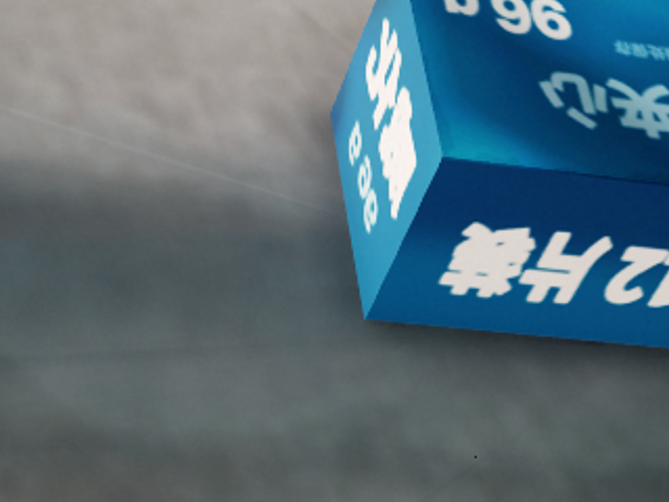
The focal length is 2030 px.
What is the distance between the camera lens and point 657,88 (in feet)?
1.212

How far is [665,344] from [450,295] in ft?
0.159

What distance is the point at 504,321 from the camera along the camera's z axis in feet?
1.243

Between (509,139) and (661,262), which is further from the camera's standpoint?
(661,262)

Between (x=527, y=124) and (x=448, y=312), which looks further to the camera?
(x=448, y=312)

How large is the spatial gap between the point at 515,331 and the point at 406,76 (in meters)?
0.055

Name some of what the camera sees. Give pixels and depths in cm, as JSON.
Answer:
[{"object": "blue box", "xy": [465, 72], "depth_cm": 35.5}]

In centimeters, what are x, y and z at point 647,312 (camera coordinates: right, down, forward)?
(5.8, 1.1, 38.3)

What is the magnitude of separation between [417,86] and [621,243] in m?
0.047

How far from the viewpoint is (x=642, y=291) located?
0.377 meters

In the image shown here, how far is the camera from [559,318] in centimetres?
38.1

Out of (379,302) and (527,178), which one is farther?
(379,302)

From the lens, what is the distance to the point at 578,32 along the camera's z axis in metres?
0.373

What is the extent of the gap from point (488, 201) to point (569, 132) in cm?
1.9

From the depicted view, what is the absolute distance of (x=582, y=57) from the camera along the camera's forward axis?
0.369 meters

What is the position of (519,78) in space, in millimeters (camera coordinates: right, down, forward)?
(33, -30, 359)

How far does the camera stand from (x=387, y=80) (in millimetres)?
372

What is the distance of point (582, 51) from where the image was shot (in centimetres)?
37.0
